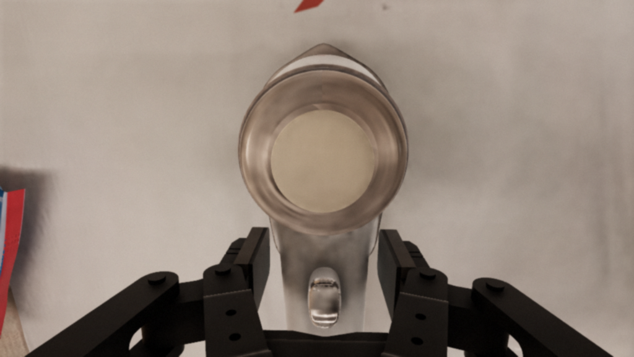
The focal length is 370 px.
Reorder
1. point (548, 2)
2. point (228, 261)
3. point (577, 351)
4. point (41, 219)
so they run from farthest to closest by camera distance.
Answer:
point (41, 219)
point (548, 2)
point (228, 261)
point (577, 351)

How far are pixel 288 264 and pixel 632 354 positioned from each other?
31.3 centimetres

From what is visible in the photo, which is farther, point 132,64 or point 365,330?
point 365,330

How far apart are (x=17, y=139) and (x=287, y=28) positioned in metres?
0.200

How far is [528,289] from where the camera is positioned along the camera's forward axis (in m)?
0.273

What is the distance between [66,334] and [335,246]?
83 mm

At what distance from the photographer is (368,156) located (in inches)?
4.08

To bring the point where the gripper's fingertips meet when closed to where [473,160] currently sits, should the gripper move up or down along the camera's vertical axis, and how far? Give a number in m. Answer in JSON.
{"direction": "up", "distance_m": 0.044}

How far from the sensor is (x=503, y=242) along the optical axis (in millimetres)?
264

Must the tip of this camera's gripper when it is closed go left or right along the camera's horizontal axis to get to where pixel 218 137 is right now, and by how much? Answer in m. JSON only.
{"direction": "left", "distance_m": 0.070}

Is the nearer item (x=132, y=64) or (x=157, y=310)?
(x=157, y=310)

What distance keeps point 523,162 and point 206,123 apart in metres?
0.218

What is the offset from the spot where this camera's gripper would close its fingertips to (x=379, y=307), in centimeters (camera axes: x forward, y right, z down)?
(12.3, 4.5, 6.6)

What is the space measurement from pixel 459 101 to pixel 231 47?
15.3cm

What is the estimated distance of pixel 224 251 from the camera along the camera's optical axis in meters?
0.269

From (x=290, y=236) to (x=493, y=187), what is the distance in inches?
7.03

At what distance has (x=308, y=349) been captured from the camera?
0.270 ft

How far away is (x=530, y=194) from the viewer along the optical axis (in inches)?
10.06

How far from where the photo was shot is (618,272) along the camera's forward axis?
267 mm

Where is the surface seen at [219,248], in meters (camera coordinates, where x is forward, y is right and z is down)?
(0.268, -0.072, 0.052)

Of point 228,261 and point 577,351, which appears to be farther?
point 228,261

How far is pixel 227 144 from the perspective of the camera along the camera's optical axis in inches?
9.82

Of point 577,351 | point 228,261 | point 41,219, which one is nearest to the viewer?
point 577,351

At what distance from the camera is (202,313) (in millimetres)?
109

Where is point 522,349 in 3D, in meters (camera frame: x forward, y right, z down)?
(0.089, 0.050, 0.042)

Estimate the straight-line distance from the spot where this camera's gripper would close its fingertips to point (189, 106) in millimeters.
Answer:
148

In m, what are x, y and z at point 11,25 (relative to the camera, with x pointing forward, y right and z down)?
(0.233, -0.195, -0.098)
